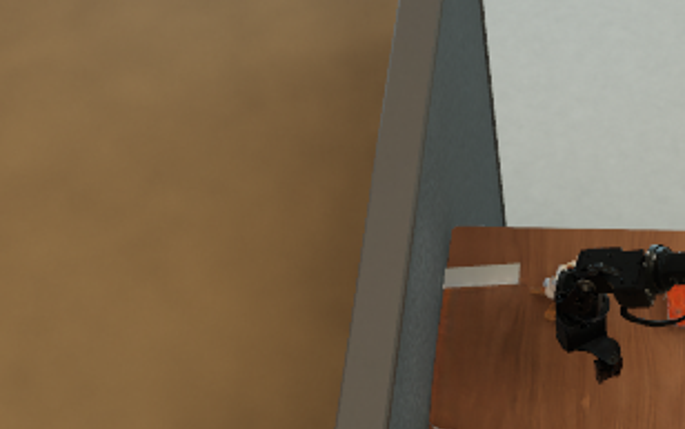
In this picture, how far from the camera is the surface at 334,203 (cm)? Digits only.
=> 207
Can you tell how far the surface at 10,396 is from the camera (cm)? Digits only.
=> 196
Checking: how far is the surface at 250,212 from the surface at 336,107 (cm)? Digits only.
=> 21
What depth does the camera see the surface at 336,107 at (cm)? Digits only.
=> 217
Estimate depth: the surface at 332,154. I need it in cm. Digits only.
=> 212
